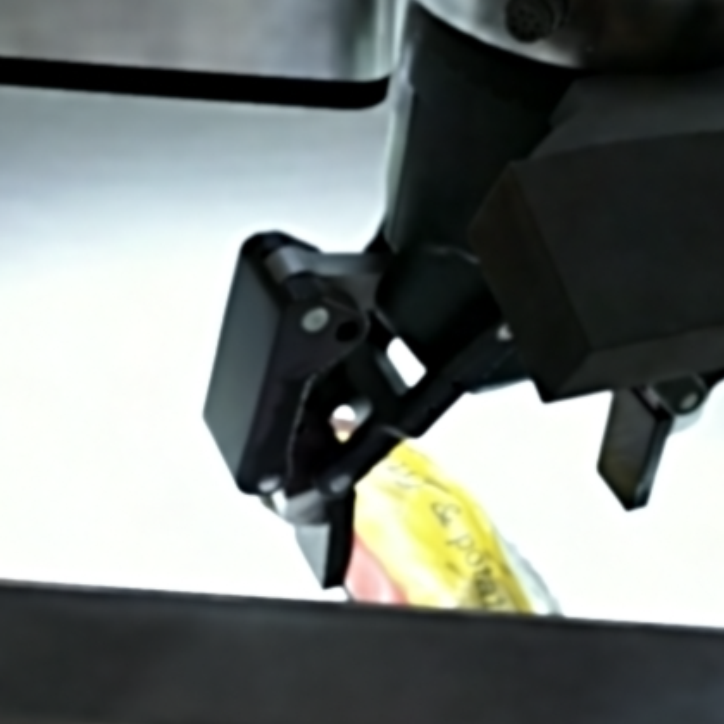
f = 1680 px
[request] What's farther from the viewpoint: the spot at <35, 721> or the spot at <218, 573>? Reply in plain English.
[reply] Of the spot at <35, 721> and the spot at <218, 573>, the more distant from the viewpoint is the spot at <218, 573>.
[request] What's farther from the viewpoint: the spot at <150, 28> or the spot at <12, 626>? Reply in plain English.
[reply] Of the spot at <150, 28> and the spot at <12, 626>, the more distant from the viewpoint is the spot at <150, 28>.
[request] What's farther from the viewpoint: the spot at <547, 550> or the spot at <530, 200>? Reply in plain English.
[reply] Of the spot at <547, 550> and the spot at <530, 200>, the more distant from the viewpoint is the spot at <547, 550>.
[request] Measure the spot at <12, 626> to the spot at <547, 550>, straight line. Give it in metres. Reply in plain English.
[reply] Measured point to point, the spot at <12, 626> and the spot at <547, 550> are 0.28 m apart.
